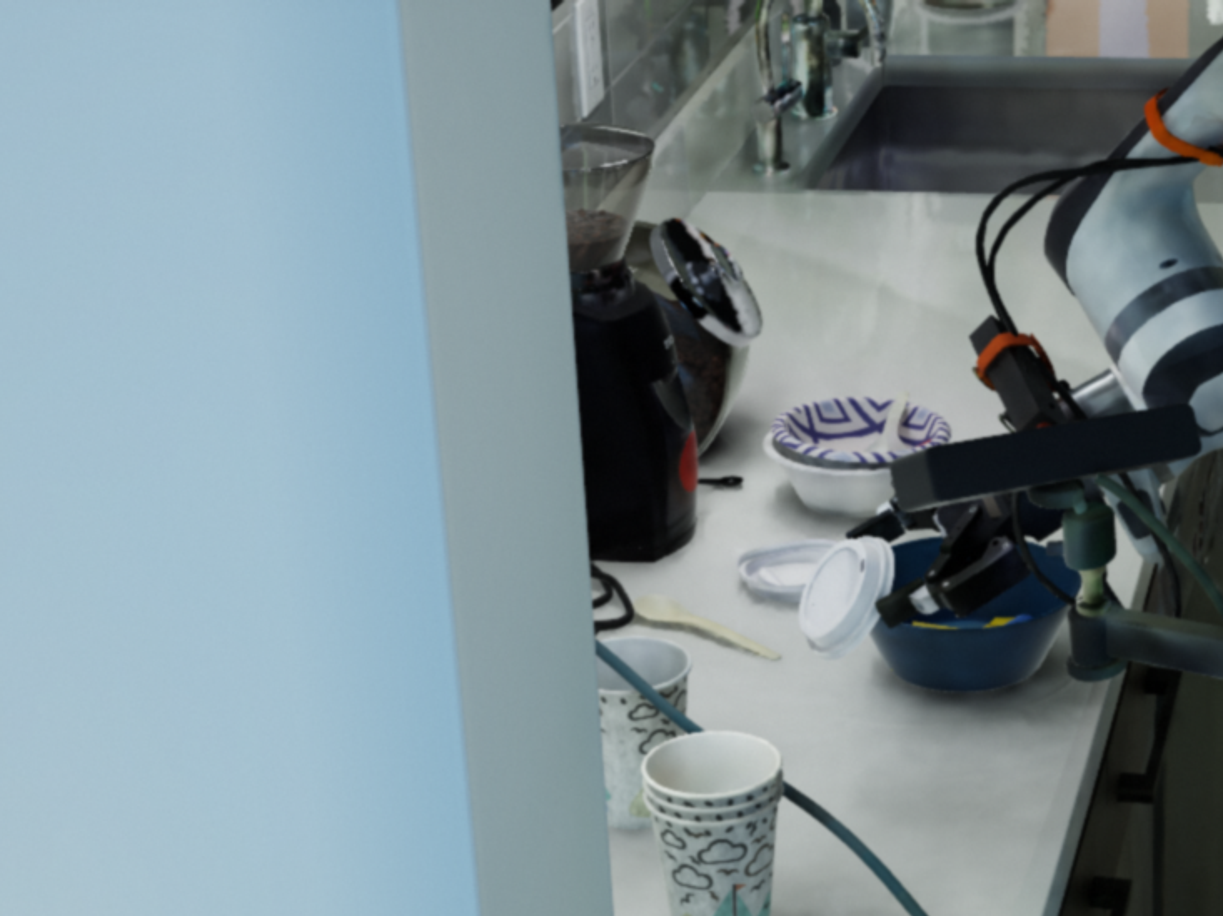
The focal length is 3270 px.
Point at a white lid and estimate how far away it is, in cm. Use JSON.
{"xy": [846, 576], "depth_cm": 226.2}
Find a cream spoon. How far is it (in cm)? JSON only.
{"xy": [651, 609], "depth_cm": 258.9}
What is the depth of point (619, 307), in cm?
262.6
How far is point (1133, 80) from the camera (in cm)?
401.4
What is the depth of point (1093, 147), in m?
4.065
